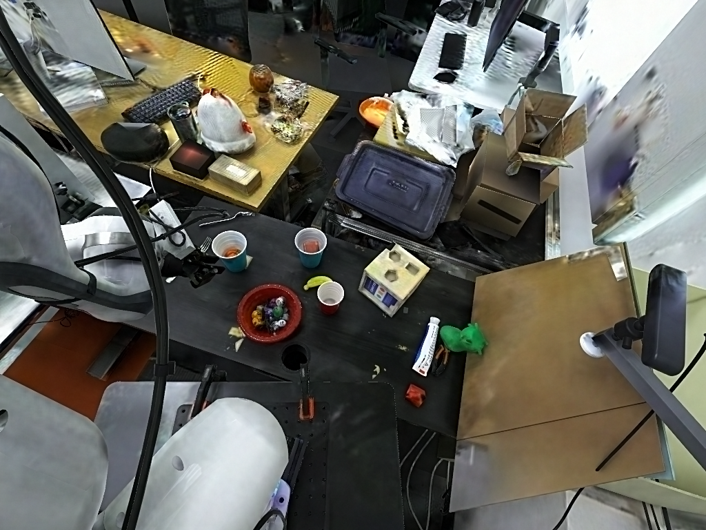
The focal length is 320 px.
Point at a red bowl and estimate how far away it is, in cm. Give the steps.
Location: (261, 294)
Edges: (237, 313), (301, 313)
Size in the image = 301 - 237 = 64 px
True size ≈ 17.9 cm
Distance from the camera = focal length · true size / size in the image = 320 · 17.9 / 64 = 89.5 cm
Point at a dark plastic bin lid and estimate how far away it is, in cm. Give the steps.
Location: (411, 199)
Edges: (343, 159), (447, 211)
Size in the image = √((447 - 343)² + (211 - 159)²) = 116 px
True size ≈ 39.6 cm
Distance from the camera = focal length · true size / size in the image = 320 · 39.6 / 116 = 109.2 cm
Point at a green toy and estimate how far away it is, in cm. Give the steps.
Location: (451, 337)
Edges: (443, 341), (483, 338)
Size in the image = √((483 - 443)² + (341 - 338)²) = 40 px
True size ≈ 11.3 cm
Distance from the camera = focal length · true size / size in the image = 320 · 11.3 / 40 = 90.4 cm
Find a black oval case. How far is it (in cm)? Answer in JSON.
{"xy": [140, 143], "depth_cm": 110.5}
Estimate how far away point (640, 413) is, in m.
0.58
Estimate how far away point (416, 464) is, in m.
1.45
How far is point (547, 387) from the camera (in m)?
0.72
